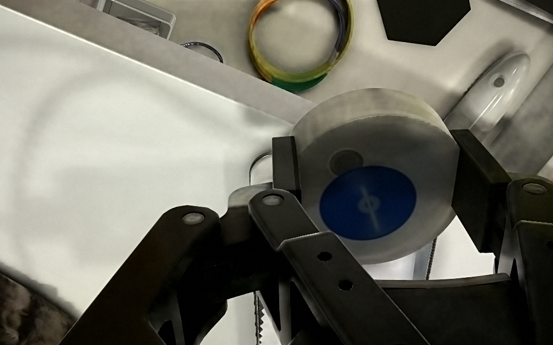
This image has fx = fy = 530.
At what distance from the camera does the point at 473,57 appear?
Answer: 36.4 centimetres.
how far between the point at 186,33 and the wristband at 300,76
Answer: 7.9 centimetres.
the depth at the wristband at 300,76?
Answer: 35.1 centimetres.
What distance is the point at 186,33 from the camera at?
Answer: 34.6 centimetres.
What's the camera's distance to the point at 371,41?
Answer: 35.4 centimetres.
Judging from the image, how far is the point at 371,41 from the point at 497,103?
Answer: 9.3 centimetres.
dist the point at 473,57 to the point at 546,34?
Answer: 4.9 centimetres.
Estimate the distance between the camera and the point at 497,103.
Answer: 35.0 centimetres.
